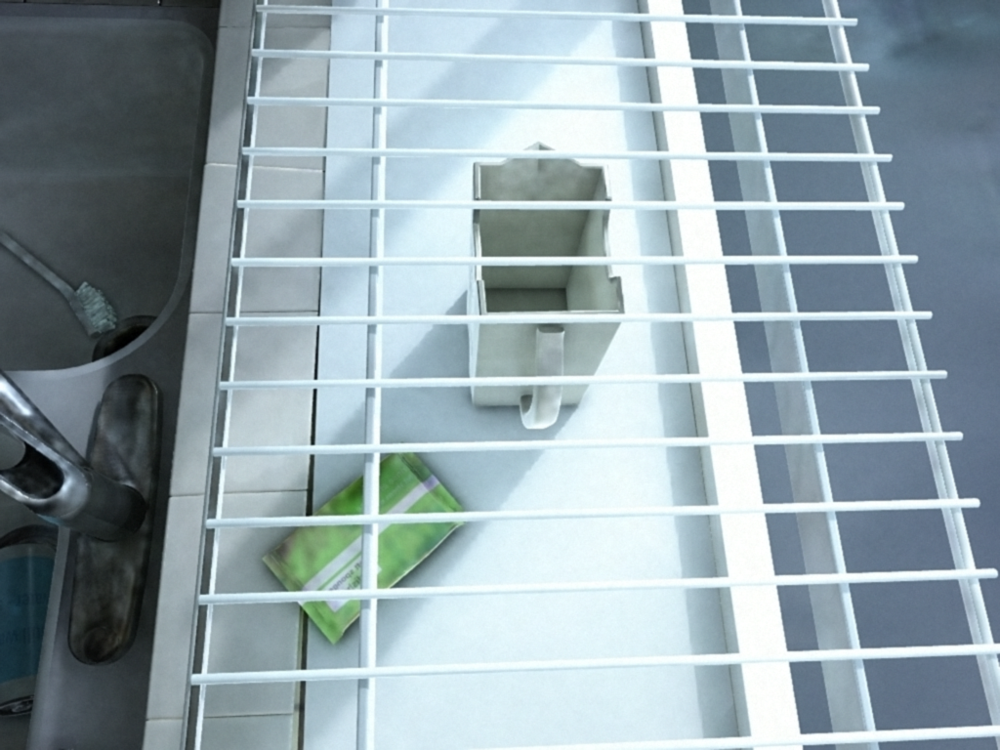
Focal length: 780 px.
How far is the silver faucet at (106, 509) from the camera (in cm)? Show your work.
Real size ≈ 24.5 cm
Endpoints: (87, 664), (123, 375)
Apparent size = √((123 - 87)² + (664 - 375)²) = 291 px
Depth = focal length × real size / apparent size = 780 × 24.5 / 291 = 65.7 cm
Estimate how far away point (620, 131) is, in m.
0.738
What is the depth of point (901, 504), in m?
0.284
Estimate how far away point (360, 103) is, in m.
0.332
